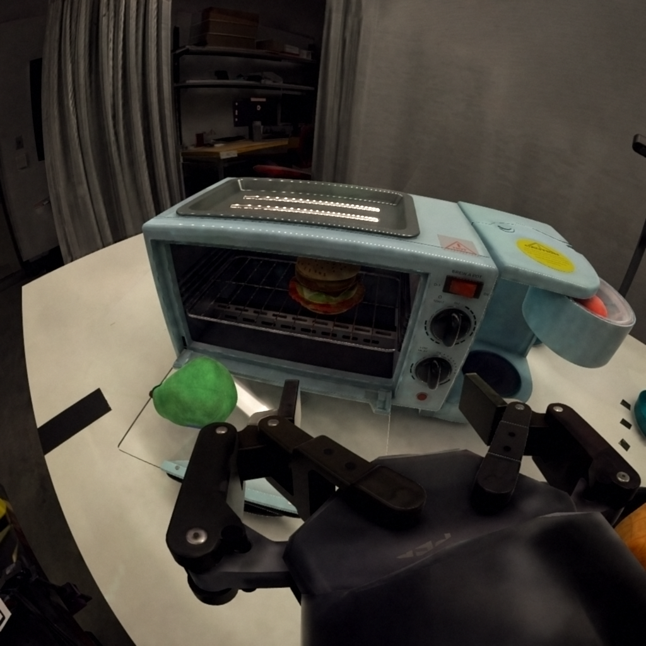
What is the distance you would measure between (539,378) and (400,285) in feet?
0.866

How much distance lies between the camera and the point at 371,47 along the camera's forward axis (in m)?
0.838

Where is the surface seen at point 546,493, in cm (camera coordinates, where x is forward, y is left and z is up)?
(6.8, -6.5, -4.9)

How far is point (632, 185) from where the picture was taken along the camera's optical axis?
20.99 inches

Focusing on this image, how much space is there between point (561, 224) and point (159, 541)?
3.707 feet

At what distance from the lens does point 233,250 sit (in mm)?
438

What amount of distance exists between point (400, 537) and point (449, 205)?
363mm

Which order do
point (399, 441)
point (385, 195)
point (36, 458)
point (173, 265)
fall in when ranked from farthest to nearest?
point (36, 458)
point (385, 195)
point (399, 441)
point (173, 265)

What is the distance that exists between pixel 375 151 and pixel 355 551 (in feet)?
4.067

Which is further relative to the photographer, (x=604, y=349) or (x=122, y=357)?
(x=122, y=357)

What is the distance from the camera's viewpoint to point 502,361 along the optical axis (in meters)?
0.371

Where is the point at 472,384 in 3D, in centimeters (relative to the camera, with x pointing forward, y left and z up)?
(14.5, -7.4, -3.0)

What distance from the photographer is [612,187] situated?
0.583 metres

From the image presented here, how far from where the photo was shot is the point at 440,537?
0.061 m

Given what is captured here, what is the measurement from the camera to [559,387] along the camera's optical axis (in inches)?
15.27

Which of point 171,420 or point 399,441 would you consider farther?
point 399,441

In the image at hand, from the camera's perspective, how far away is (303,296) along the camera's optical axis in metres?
0.337
